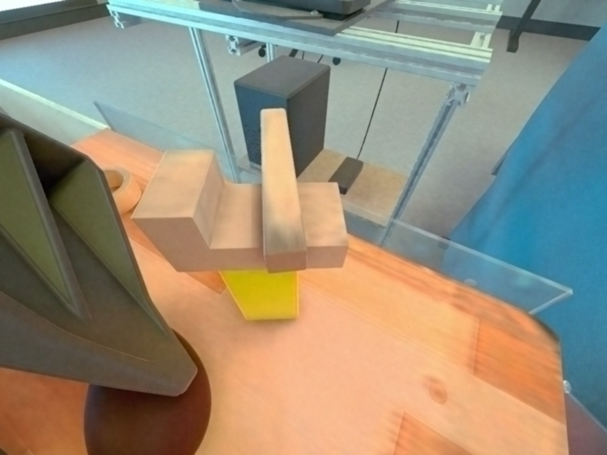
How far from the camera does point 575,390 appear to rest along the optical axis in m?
0.177

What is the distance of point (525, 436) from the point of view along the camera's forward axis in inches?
4.04

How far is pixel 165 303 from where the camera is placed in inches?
5.35

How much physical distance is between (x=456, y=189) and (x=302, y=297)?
1.068 metres

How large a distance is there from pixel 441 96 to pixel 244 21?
5.380 feet

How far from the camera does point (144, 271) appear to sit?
0.148m

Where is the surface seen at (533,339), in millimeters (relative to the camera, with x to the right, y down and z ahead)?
(122, 59, 126)

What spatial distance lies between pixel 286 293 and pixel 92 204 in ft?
0.245

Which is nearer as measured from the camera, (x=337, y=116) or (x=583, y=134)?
(x=583, y=134)

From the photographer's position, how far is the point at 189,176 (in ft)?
0.223

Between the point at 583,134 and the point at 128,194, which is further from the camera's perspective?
the point at 583,134

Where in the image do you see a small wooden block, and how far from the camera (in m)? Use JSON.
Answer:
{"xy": [196, 196], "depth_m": 0.063}

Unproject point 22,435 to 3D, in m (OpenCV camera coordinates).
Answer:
(-0.118, 0.088, 0.101)

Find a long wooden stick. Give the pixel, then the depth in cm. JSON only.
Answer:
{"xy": [275, 137], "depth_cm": 8.6}

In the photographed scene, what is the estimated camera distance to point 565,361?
0.195 metres

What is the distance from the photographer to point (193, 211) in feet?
0.197

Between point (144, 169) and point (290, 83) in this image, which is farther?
point (290, 83)

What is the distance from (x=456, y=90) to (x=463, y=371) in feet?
0.792

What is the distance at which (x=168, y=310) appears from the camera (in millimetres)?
133
